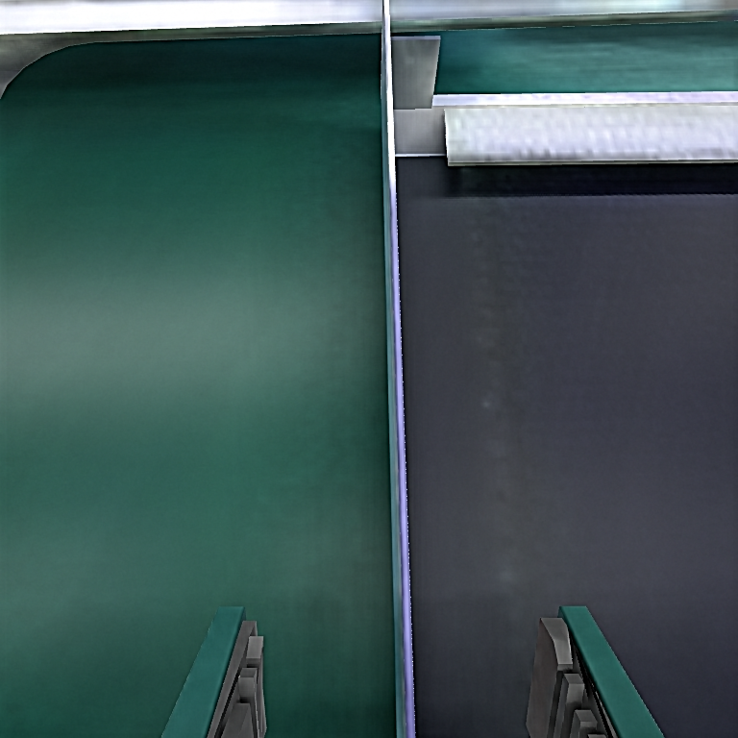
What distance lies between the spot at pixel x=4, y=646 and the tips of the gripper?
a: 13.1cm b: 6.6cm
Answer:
a
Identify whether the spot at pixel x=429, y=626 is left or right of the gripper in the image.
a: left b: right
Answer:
b
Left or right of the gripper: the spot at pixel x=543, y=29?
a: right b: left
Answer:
a
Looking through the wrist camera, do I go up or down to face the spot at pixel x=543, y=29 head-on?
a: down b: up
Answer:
b
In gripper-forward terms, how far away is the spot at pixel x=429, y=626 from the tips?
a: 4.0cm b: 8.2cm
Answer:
a
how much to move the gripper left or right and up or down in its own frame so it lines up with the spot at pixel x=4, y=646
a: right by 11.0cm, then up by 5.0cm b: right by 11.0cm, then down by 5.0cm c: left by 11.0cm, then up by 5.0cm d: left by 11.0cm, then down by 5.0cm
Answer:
d
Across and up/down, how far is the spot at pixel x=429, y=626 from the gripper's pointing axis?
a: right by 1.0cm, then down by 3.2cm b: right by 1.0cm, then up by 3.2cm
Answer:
a
